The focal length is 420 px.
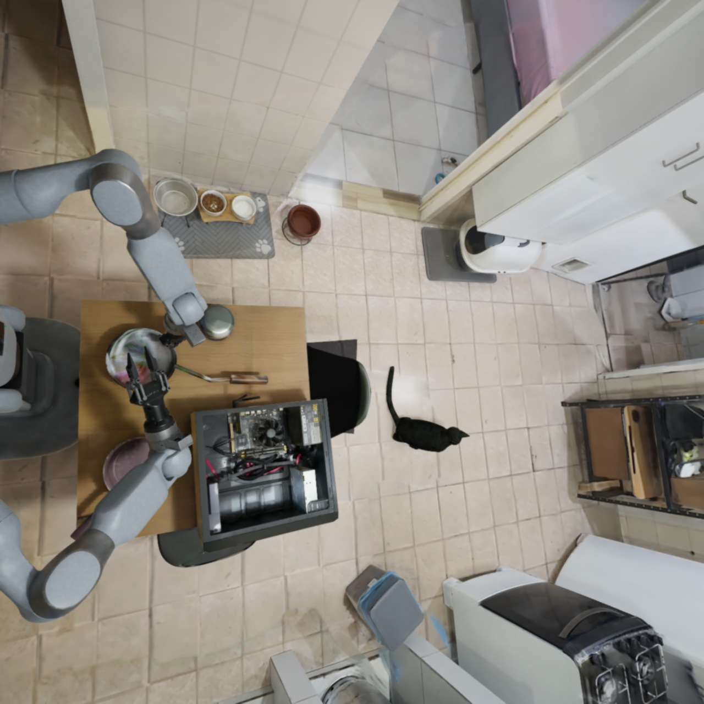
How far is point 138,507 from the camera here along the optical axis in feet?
3.010

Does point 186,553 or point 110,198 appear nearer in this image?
point 110,198

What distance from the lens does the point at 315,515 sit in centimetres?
130.8

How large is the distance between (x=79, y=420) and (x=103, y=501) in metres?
0.464

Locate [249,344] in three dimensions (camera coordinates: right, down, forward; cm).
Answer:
(-36.8, -2.7, 150.0)

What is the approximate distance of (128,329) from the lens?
134.4cm

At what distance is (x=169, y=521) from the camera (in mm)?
1302

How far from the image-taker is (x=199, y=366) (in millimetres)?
1415

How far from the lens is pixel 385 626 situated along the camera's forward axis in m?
1.975

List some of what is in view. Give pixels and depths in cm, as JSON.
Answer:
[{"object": "brown clay water bowl", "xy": [298, 223], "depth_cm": 238.4}, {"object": "steel pet bowl", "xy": [169, 194], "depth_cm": 210.1}, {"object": "waste bin", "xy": [401, 615], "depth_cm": 201.7}, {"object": "grey floor mat", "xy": [432, 274], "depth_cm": 286.7}]

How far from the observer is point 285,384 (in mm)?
1531

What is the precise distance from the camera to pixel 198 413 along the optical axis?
121.4 centimetres

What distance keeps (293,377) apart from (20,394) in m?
0.797

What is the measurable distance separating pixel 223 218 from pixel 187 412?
1264mm

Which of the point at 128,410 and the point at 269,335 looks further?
the point at 269,335

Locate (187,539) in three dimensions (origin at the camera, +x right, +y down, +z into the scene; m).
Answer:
(-0.561, 0.642, 1.420)

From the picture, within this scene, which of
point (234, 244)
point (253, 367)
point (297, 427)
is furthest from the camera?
point (234, 244)

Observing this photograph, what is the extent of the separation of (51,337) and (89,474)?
73.7cm
